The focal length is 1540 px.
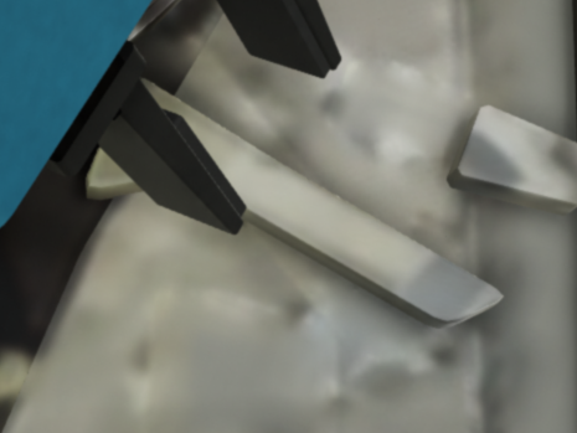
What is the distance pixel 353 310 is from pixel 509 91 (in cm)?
7.7

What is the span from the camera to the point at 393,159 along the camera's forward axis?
0.417 metres

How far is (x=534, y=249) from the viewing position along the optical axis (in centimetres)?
41.6

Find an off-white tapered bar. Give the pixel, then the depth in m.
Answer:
(362, 254), 0.399 m

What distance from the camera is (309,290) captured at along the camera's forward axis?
405mm

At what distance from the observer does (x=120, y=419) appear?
390 mm

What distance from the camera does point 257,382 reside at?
1.302ft

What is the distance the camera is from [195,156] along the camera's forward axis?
12.85 inches

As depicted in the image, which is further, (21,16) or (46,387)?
(46,387)

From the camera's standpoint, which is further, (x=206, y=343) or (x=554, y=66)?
(x=554, y=66)

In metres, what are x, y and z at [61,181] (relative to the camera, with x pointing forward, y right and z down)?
(0.405, -0.060, -0.009)

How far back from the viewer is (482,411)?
1.322 ft

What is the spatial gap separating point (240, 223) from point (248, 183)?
0.050m

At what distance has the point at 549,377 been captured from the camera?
40.8 centimetres

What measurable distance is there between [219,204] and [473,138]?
9.6 centimetres

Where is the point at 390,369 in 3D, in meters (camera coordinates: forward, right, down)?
(0.402, 0.027, 0.040)

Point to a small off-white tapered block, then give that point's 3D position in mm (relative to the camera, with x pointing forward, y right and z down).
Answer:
(510, 159), at (409, 59, -15)

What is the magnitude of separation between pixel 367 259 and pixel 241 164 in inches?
1.62

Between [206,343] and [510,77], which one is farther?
[510,77]
